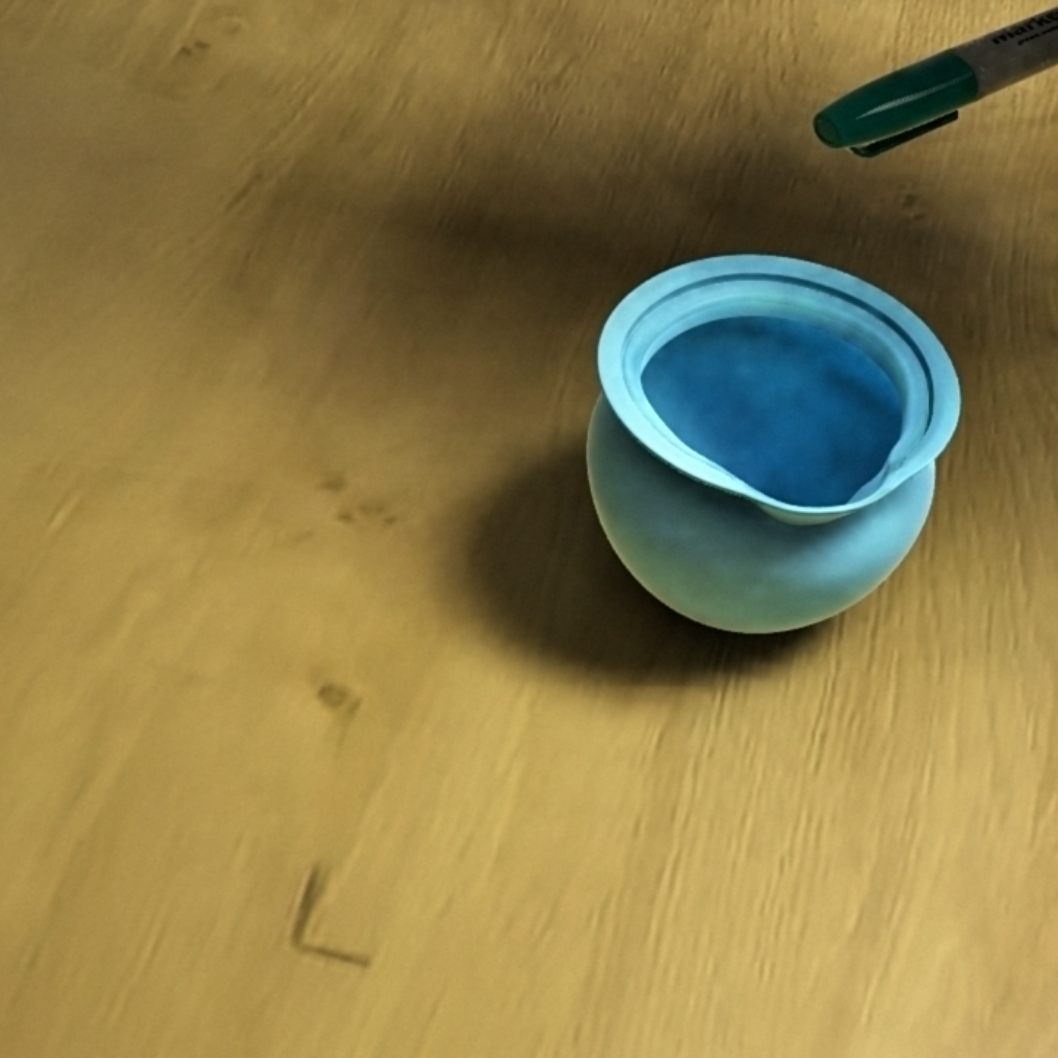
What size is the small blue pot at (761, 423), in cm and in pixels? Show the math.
Physical size ≈ 11.2 cm
Opposite edges: (701, 622), (815, 263)
Size in pixels = √((815 − 701)² + (622 − 263)²) = 377 px
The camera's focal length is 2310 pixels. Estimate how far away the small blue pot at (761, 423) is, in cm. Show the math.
Distance from the camera = focal length × physical size ÷ size in pixels = 2310 × 11.2 ÷ 377 = 68.6 cm
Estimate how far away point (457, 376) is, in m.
0.731
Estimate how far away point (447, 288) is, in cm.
76.0
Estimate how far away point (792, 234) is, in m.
0.806
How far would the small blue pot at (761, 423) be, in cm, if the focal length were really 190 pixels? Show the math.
Distance from the camera = focal length × physical size ÷ size in pixels = 190 × 11.2 ÷ 377 = 5.6 cm
